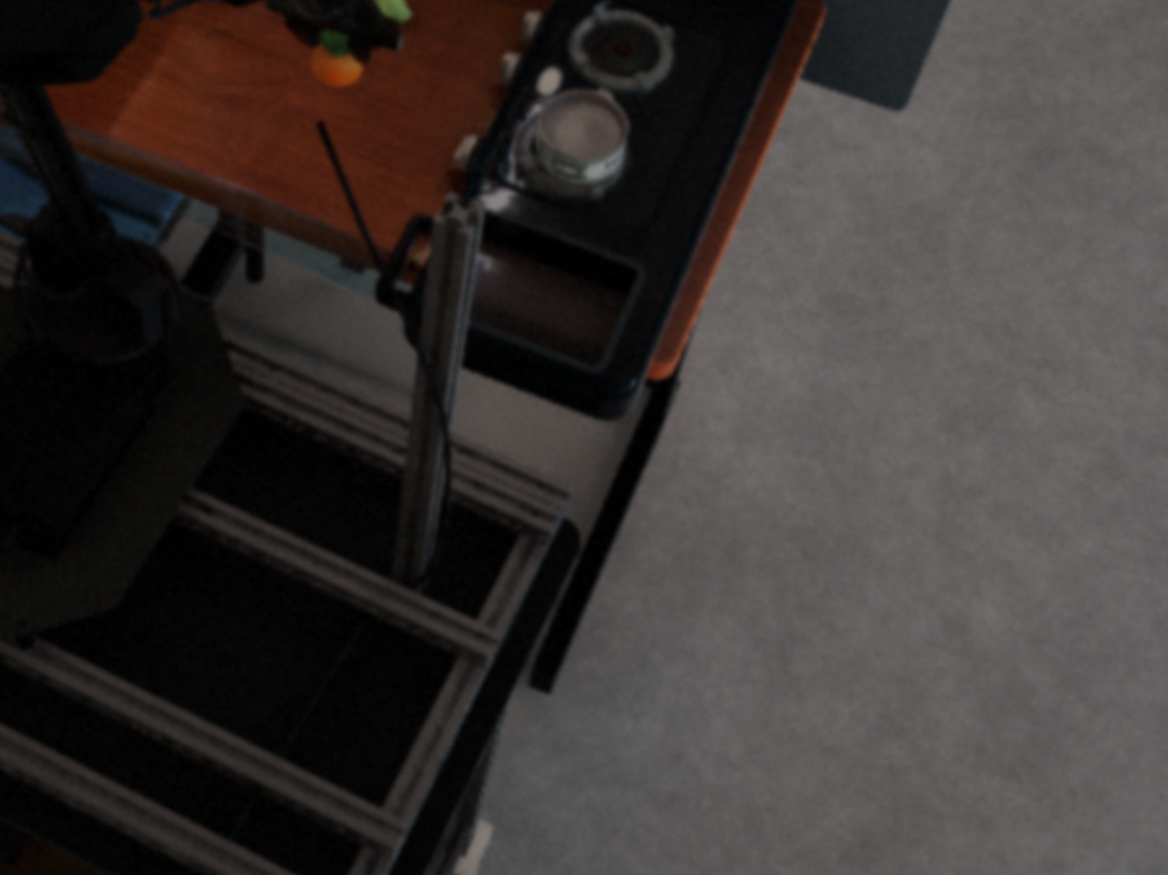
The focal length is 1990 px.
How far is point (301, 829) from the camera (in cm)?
125.0
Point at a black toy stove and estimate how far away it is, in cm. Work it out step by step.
Pixel: (594, 299)
Opposite edges: (500, 106), (719, 195)
Span in pixels = sqrt((719 - 500)^2 + (195 - 106)^2) = 236 px
Physical span: about 17.9 cm
Depth = focal length * physical span / span in pixels = 1990 * 17.9 / 236 = 150.9 cm
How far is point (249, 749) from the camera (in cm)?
123.8
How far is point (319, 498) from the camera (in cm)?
138.4
